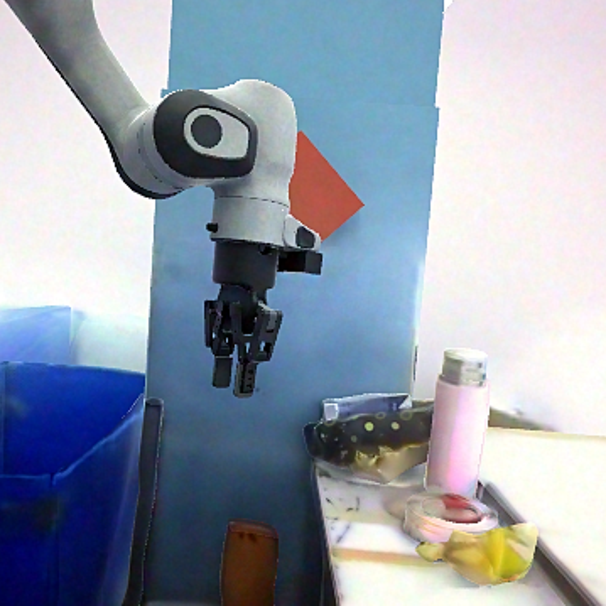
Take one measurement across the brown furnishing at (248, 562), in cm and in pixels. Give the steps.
Physical size: about 7.3 cm
Endpoints: (221, 562), (278, 562)
Size in the image = 278 - 221 = 57 px
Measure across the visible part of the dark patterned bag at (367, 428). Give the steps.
Physical size: about 13.4 cm
Endpoints: (367, 393), (367, 480)
Size in the image = 480 - 393 = 87 px
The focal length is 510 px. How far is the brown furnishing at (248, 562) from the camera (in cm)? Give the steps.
Depth = focal length * physical size / size in the image = 510 * 7.3 / 57 = 65.3 cm
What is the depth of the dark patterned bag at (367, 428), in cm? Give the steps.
Depth = focal length * physical size / size in the image = 510 * 13.4 / 87 = 78.6 cm
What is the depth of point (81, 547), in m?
0.817
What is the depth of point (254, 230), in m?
0.550
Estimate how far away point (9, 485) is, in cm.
72.8
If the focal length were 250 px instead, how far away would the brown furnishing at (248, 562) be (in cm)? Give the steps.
Depth = focal length * physical size / size in the image = 250 * 7.3 / 57 = 32.0 cm
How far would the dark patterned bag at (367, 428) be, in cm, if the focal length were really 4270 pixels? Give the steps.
Depth = focal length * physical size / size in the image = 4270 * 13.4 / 87 = 657.7 cm
